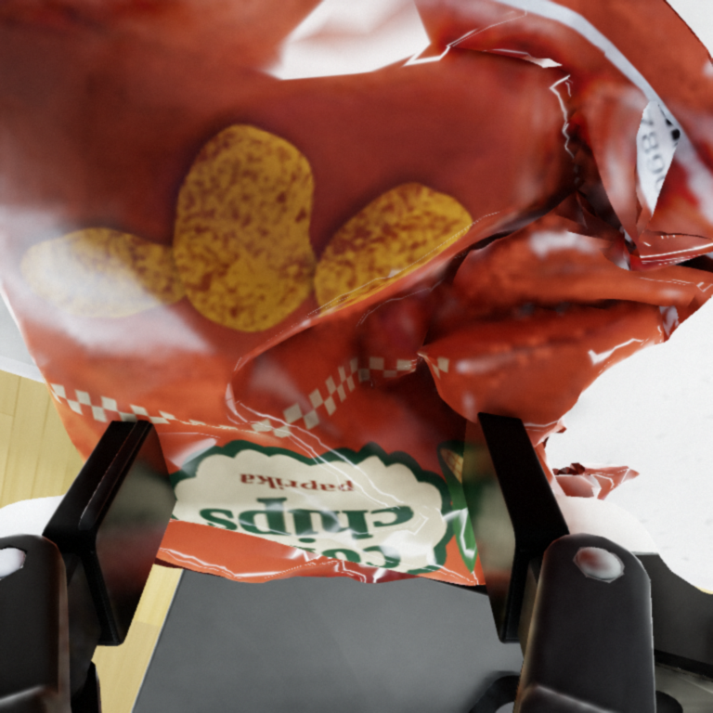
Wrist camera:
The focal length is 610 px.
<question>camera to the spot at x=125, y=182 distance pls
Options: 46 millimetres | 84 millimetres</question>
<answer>84 millimetres</answer>
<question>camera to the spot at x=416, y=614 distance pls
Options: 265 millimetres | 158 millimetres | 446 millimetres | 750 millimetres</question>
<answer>265 millimetres</answer>
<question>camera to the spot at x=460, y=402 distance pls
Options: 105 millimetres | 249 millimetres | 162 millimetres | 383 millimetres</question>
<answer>105 millimetres</answer>
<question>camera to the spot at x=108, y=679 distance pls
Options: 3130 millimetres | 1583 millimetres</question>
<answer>1583 millimetres</answer>
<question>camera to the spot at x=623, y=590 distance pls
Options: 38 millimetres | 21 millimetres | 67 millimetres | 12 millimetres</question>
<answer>67 millimetres</answer>
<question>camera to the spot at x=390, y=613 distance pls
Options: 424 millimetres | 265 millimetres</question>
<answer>265 millimetres</answer>
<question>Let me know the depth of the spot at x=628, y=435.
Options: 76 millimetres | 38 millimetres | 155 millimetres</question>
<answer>155 millimetres</answer>
